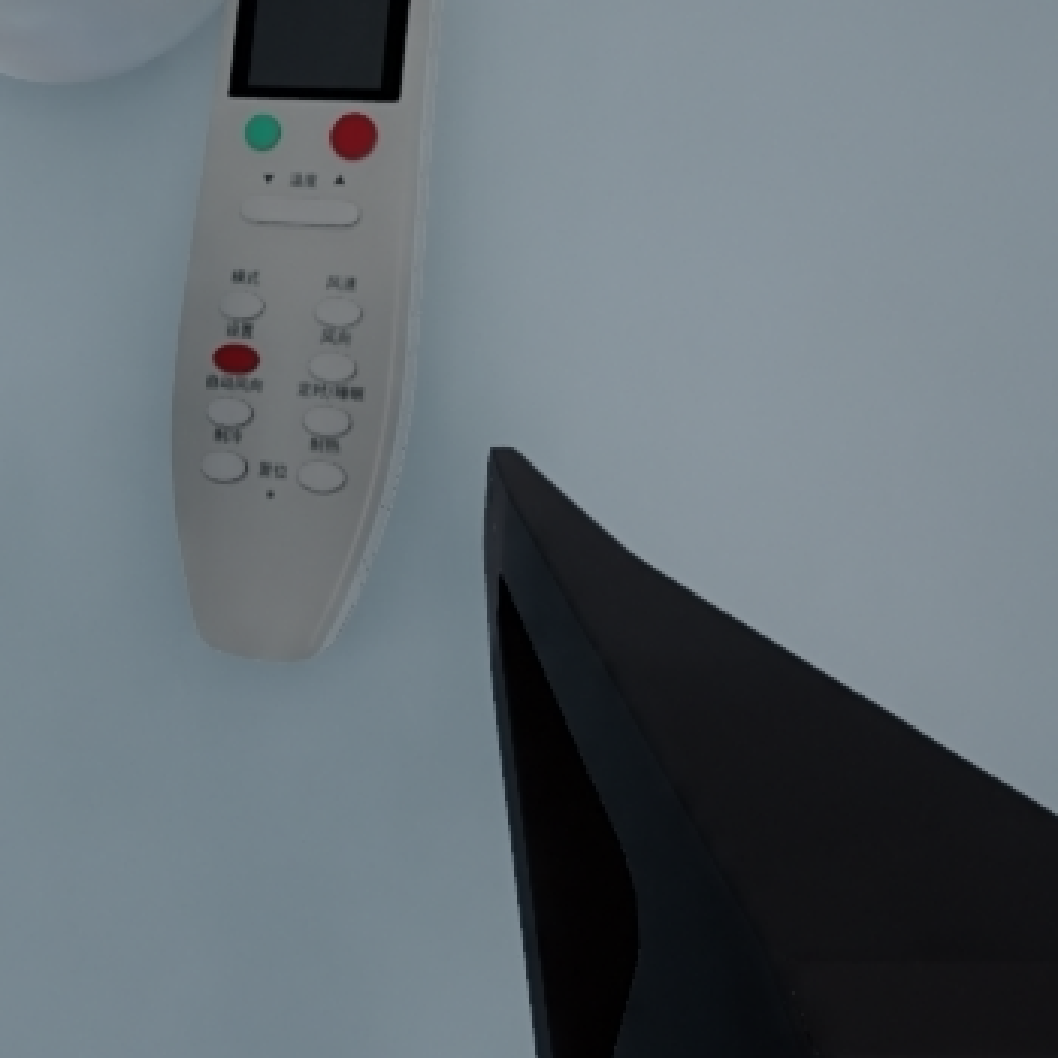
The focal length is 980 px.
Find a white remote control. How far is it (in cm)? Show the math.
Location: (252, 334)
Endpoints: (188, 275), (419, 299)
Span in the image = sqrt((419 - 188)**2 + (299 - 275)**2) = 232 px
Physical span ~ 4.1 cm
Distance = focal length * physical span / span in the image = 980 * 4.1 / 232 = 17.3 cm
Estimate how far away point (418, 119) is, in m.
0.167
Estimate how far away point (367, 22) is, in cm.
16.9
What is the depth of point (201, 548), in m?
0.167
